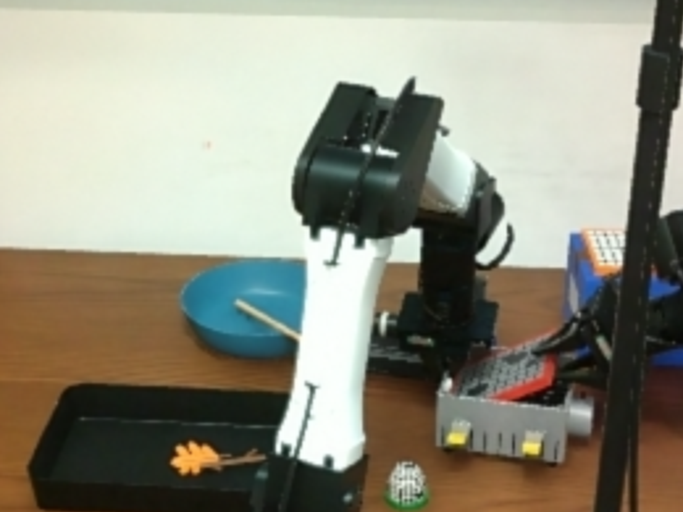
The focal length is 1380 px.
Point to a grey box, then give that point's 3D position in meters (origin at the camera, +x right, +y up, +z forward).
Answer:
(529,429), at (0.196, -0.181, 1.443)

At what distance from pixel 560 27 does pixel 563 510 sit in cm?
64.9

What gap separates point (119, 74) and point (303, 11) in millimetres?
260

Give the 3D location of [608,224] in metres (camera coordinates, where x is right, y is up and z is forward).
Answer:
(0.359, 0.042, 1.864)

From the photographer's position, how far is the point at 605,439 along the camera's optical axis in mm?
1086

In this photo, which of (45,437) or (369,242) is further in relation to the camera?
(45,437)

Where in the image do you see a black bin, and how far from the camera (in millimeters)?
(124, 439), 1504 millimeters

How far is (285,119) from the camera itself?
182.8 centimetres

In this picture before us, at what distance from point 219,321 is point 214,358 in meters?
0.085

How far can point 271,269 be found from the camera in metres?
1.798

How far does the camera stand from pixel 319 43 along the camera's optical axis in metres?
1.779

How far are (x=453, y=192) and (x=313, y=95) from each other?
560 millimetres

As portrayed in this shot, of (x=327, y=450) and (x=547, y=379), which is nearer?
(x=327, y=450)

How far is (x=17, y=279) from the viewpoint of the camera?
185.4 centimetres

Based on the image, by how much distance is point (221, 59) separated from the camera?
1.797 metres

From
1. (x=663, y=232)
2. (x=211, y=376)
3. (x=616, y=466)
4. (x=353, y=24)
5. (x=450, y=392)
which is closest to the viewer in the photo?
(x=616, y=466)

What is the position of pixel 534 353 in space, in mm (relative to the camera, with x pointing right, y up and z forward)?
(204, -103, 1458)

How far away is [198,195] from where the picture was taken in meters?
1.886

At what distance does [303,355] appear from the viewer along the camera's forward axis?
114.0 centimetres
